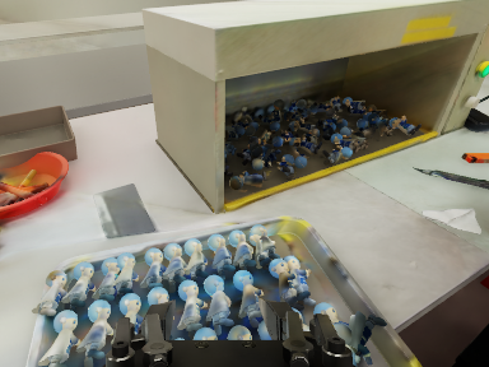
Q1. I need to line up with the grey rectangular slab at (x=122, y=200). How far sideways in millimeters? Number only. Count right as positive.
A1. -153

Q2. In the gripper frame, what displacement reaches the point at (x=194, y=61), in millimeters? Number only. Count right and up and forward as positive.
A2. (-24, 267, 181)

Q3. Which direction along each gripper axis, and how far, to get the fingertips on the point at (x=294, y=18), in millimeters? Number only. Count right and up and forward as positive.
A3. (107, 309, 151)

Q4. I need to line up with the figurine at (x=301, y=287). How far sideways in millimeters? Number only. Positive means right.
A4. 102

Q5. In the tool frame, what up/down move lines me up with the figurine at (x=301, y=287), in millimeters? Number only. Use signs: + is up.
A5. -24

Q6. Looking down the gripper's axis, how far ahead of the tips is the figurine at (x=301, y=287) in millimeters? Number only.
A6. 133

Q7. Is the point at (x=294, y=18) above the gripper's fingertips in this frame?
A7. yes

